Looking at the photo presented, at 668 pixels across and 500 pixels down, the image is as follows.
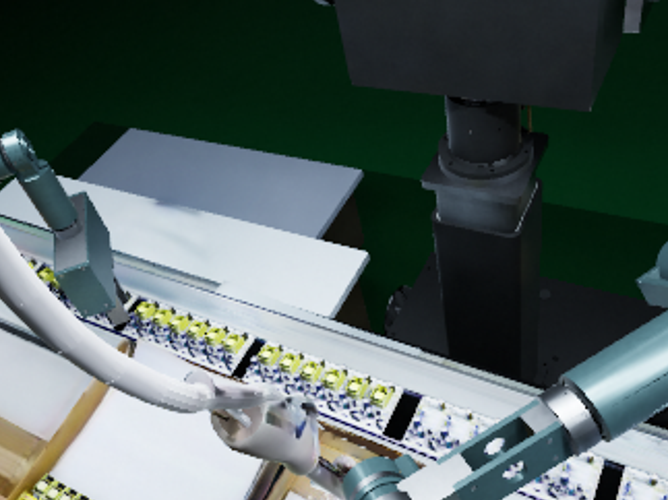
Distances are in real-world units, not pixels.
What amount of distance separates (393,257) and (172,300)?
3.762 ft

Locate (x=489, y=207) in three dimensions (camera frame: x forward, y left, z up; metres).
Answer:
(1.006, -0.226, 0.063)

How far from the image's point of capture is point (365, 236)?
2.216 meters

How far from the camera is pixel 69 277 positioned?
78.9 cm

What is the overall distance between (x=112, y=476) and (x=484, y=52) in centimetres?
68.4

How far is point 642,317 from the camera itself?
1516 mm

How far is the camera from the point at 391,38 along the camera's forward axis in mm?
846

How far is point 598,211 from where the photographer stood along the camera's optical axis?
2101mm

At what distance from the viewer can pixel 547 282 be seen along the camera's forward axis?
162.8 centimetres

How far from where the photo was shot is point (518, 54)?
0.784m

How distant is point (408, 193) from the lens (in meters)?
2.320

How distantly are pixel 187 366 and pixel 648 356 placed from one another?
59.9 centimetres

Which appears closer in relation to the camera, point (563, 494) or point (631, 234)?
point (563, 494)

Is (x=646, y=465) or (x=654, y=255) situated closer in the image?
(x=646, y=465)

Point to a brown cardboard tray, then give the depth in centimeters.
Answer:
[67, 426], 86.9 centimeters

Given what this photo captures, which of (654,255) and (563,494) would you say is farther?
(654,255)

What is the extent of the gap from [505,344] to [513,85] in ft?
1.792

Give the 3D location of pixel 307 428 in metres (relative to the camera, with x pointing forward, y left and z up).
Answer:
(0.560, 0.023, -0.147)

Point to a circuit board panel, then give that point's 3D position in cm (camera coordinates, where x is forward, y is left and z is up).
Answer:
(371, 414), at (85.9, -4.6, -20.6)
